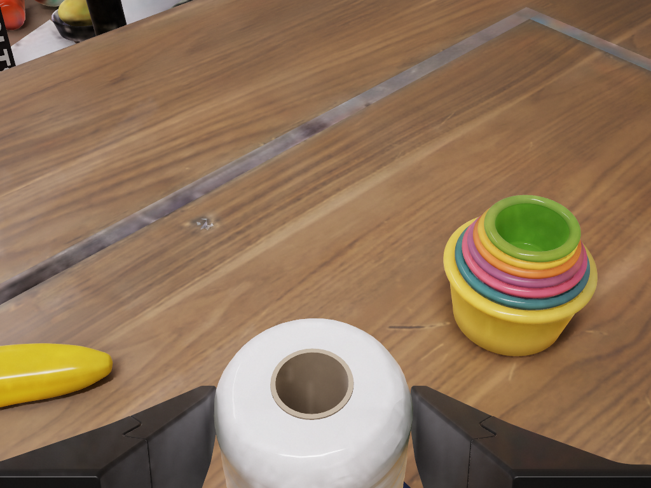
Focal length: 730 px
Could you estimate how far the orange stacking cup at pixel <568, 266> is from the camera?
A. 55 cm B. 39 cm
B
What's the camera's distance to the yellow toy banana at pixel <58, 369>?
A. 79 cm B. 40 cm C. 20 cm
B
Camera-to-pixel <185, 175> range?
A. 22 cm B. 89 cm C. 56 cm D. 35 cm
C
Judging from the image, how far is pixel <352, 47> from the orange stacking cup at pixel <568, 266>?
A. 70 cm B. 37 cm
B
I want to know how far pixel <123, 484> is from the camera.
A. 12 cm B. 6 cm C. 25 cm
A
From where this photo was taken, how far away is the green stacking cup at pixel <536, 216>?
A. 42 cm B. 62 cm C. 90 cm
A
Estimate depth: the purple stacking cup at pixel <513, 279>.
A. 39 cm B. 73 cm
A
